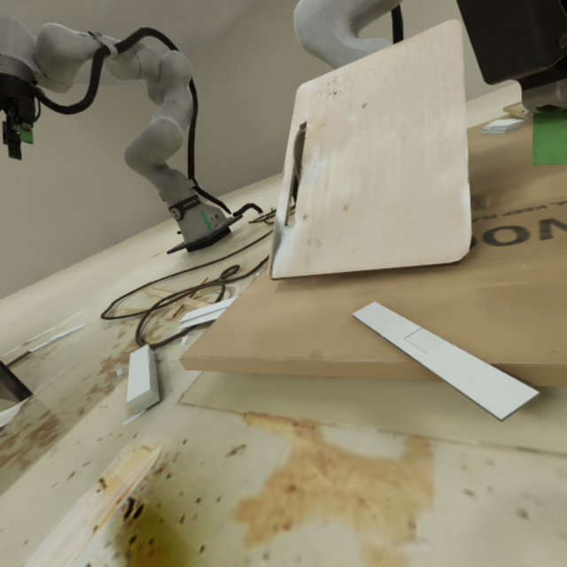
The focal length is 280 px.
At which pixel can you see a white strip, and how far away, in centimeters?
[492, 399], 14.4 centimeters

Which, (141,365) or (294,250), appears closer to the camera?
(294,250)

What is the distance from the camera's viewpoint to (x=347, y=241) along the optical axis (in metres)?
0.322

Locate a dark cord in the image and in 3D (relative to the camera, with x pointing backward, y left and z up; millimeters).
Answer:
[219, 299], at (-492, 113, -27)

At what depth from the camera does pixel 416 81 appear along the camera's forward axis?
34.6cm

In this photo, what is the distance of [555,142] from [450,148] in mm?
187

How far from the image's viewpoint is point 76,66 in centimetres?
74.4

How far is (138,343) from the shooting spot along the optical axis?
47.9 cm

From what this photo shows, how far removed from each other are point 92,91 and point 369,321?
0.926 metres

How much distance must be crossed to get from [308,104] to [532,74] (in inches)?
14.55

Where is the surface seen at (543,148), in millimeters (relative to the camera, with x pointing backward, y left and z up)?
(-139, -129, 67)

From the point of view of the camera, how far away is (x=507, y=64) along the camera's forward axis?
114 millimetres

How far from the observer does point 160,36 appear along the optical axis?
986 millimetres

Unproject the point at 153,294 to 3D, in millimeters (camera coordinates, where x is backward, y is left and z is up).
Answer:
(-700, 325, -28)

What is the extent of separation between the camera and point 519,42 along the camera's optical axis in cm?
10.6

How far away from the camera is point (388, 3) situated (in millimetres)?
543

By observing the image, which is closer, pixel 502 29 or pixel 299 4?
pixel 502 29

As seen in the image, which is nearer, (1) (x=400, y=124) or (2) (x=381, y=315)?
(2) (x=381, y=315)

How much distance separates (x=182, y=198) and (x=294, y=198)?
691 millimetres
